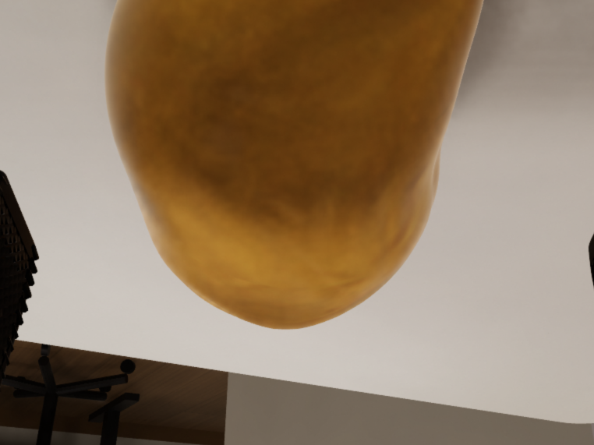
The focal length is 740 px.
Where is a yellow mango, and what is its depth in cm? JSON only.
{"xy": [236, 104], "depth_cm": 9.3}
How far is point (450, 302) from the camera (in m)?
0.304
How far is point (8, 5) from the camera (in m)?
0.149
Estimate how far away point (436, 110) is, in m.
0.105
